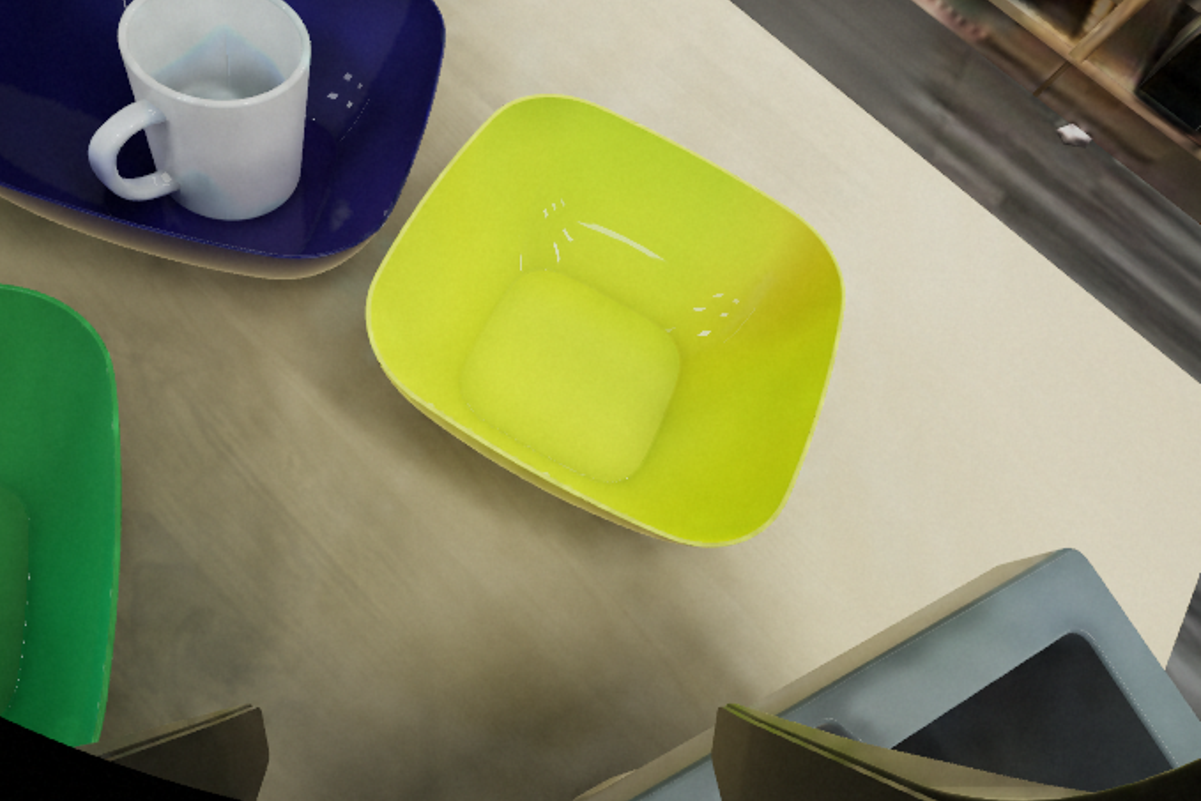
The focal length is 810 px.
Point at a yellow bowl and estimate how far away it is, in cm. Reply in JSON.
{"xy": [604, 308], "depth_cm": 44.8}
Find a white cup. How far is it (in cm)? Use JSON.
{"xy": [244, 149], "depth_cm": 36.8}
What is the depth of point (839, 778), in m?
0.080
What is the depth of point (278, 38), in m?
0.389
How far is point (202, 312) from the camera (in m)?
0.395
